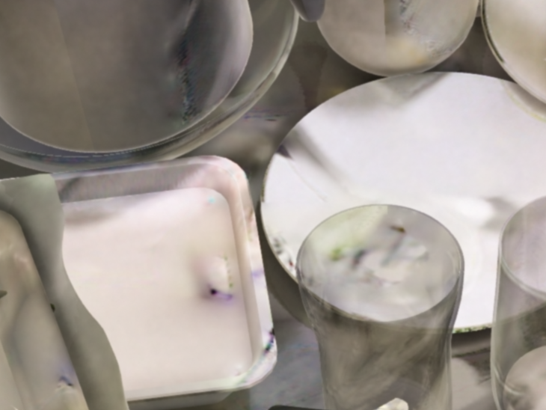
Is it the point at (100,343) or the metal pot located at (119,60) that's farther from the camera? The metal pot located at (119,60)
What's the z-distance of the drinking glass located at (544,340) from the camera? Roughly 4.6ft
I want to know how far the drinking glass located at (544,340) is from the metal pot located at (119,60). Roughly 1.0ft
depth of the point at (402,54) Roughly 5.3ft
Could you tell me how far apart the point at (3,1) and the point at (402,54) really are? Roughly 0.7ft
